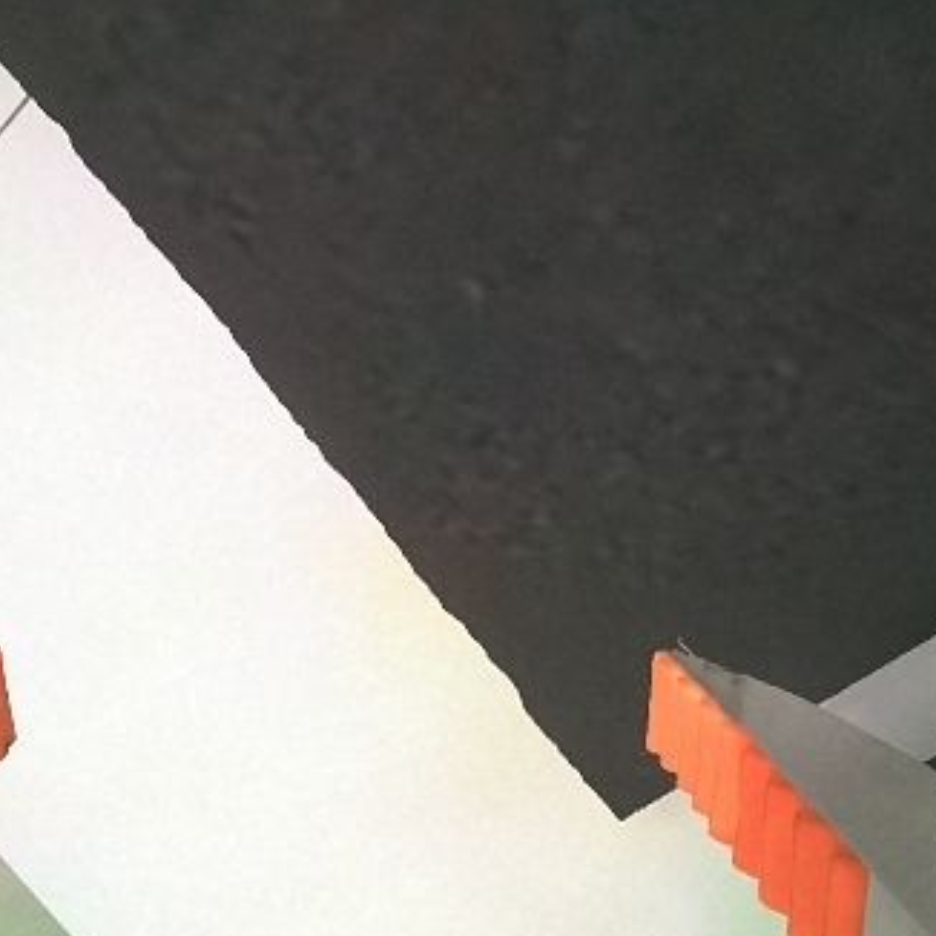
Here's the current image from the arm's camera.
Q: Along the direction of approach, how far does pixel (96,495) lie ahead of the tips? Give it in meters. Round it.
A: 0.20 m.
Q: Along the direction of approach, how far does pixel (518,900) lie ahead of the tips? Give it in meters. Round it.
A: 0.16 m.
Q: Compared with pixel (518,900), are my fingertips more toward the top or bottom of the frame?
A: Top.
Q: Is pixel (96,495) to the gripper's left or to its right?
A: Left.
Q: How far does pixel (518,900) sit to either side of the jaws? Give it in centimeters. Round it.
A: Right: 6 cm.
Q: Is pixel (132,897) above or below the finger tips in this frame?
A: Below.
